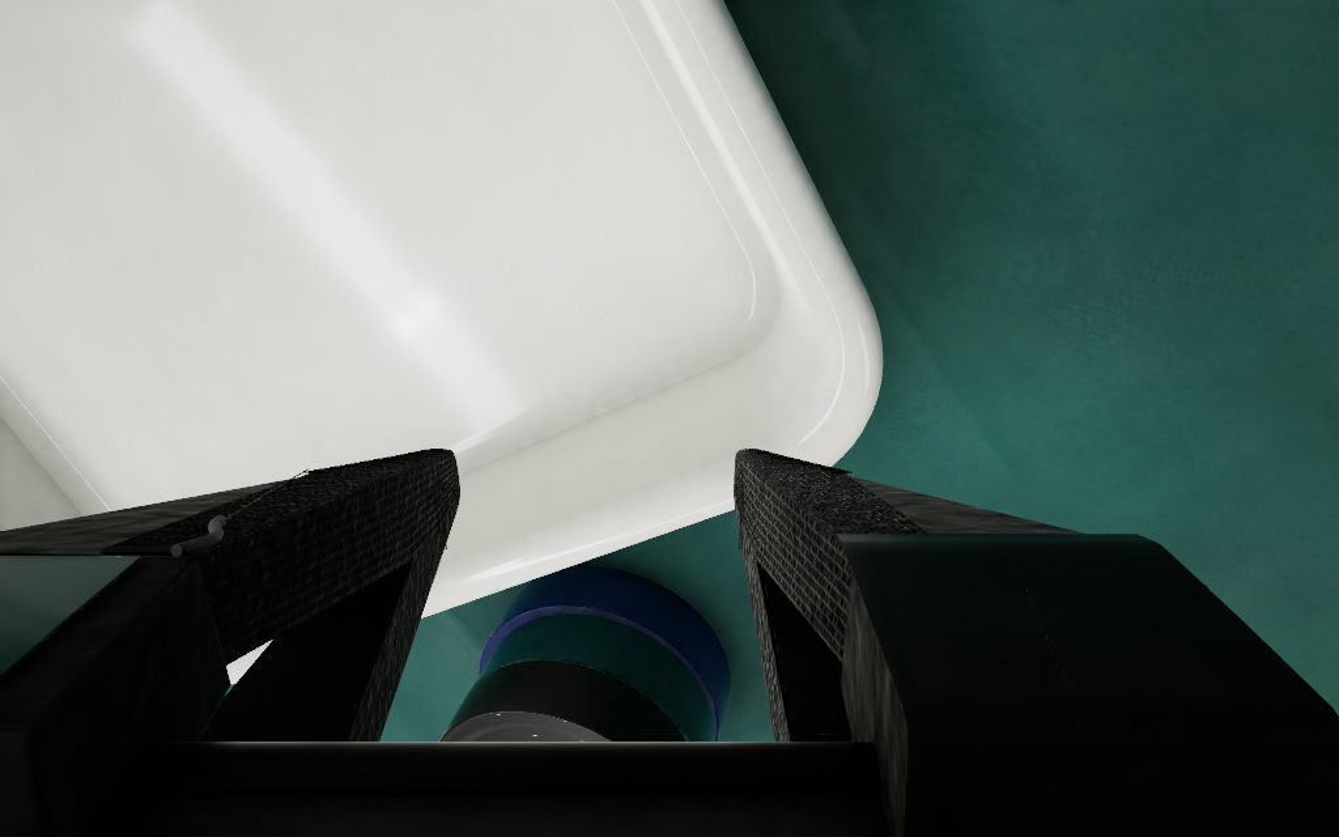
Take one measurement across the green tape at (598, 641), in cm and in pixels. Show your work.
Real span: about 6.0 cm
Edges: (501, 641), (705, 695)
Span in the image = sqrt((705 - 501)^2 + (695 - 641)^2) = 211 px
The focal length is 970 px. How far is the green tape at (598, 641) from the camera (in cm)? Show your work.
Depth = focal length * real span / span in the image = 970 * 6.0 / 211 = 27.6 cm
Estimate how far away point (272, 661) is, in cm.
12.0
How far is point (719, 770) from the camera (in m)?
0.068
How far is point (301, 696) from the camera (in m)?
0.116
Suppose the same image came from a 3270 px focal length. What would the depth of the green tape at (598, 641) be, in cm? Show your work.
Depth = focal length * real span / span in the image = 3270 * 6.0 / 211 = 93.0 cm
